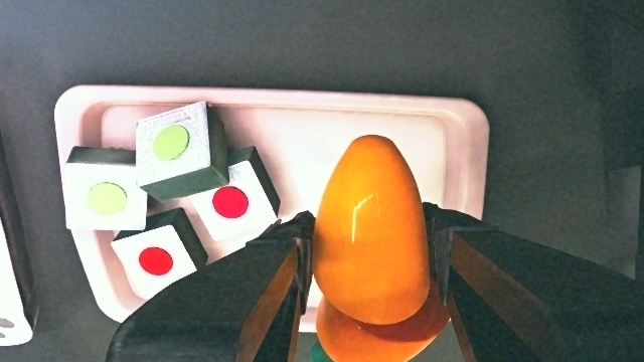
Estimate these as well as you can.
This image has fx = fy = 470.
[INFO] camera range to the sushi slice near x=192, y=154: 21.2 cm
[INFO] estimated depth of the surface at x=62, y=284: 29.1 cm
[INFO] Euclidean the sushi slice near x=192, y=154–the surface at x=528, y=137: 17.1 cm
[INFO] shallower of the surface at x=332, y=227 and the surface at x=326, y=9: the surface at x=332, y=227
